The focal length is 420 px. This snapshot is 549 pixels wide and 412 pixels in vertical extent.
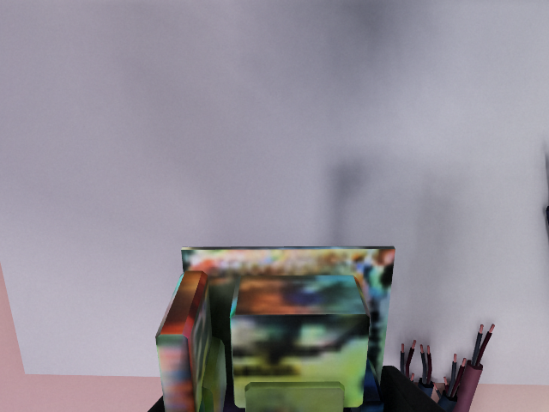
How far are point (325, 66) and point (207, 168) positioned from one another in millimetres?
54

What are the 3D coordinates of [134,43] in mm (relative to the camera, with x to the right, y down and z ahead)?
(-46, -53, 137)

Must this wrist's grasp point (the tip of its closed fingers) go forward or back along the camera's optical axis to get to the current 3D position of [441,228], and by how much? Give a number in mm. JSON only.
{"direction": "forward", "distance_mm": 50}

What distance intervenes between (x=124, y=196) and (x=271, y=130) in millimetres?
60

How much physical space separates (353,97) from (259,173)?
43 mm

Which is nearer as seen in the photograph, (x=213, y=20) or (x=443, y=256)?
(x=213, y=20)

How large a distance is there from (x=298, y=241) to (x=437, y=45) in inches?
3.32

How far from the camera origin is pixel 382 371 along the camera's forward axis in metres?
0.11

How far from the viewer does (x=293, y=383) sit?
0.296 feet

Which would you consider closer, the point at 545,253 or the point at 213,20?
the point at 213,20

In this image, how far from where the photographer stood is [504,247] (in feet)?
0.54

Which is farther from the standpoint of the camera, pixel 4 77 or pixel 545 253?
pixel 545 253

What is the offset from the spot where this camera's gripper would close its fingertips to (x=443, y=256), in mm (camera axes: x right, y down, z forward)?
(64, -29, 54)

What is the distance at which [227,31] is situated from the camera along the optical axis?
13.6 centimetres

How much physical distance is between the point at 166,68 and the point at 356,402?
0.375 feet

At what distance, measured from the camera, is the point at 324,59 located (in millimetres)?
139

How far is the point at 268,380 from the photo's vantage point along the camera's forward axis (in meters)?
0.09

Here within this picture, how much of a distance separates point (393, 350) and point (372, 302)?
0.09 m

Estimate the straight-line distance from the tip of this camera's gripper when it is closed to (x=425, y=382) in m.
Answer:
0.10

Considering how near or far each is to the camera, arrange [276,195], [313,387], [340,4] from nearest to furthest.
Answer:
[313,387] → [340,4] → [276,195]

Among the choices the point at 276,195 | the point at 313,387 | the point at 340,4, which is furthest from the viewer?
the point at 276,195

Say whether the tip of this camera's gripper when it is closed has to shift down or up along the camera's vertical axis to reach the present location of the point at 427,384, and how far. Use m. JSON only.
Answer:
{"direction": "down", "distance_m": 0.029}

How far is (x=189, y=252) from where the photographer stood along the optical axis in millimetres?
97

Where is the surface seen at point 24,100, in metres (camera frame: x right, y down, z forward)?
(-0.085, -0.036, 0.143)

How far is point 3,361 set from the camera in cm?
18.4

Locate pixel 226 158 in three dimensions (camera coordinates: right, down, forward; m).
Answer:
(-0.017, -0.017, 0.151)

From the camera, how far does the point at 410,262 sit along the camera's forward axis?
0.547ft
